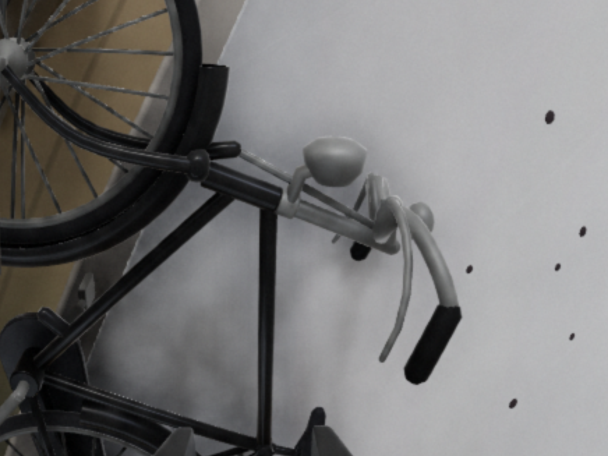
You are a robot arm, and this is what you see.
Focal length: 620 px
> So which is further, the spot at 364,225 or the spot at 311,80?
Seen from the camera, of the spot at 364,225 and the spot at 311,80 the further one is the spot at 311,80.
> So which is further, the black model bicycle near 48,364 or the spot at 71,161?
Seen from the camera, of the black model bicycle near 48,364 and the spot at 71,161 the further one is the spot at 71,161.
> So which is further, the spot at 254,446 or the spot at 162,448?
Seen from the camera, of the spot at 254,446 and the spot at 162,448 the further one is the spot at 254,446.
> How far is the spot at 364,225 from the black model bicycle near 48,364? Roughly is fine.
The distance separating the spot at 364,225 and the black model bicycle near 48,364 is roughly 7 cm.
> How far does the spot at 248,241 sit from the spot at 254,446? Roughly is fine.
The vector from the spot at 254,446 to the spot at 248,241 has a length of 5 cm.
